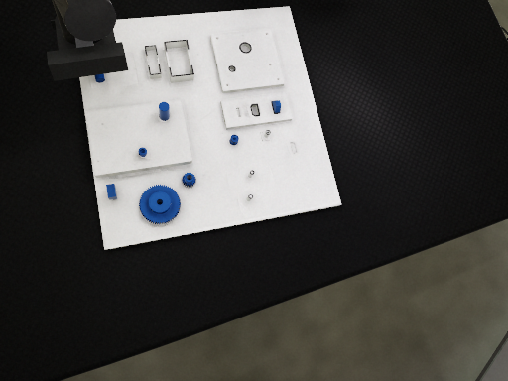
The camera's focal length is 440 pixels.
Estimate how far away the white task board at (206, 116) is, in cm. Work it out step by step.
Physical size ≈ 38.3 cm
Edge pixels: (88, 139), (313, 97)
Size in the image = √((313 - 88)² + (139 - 97)²) = 229 px
Depth = focal length · physical size / size in the image = 440 · 38.3 / 229 = 73.6 cm
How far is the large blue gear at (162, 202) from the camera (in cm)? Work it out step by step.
Physical size ≈ 6.0 cm
Edge pixels: (142, 213), (177, 195)
Size in the image = √((177 - 142)² + (213 - 195)²) = 39 px
Depth = focal length · physical size / size in the image = 440 · 6.0 / 39 = 67.7 cm
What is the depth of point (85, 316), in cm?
62.8
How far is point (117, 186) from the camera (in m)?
0.675
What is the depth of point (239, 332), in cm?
137.7
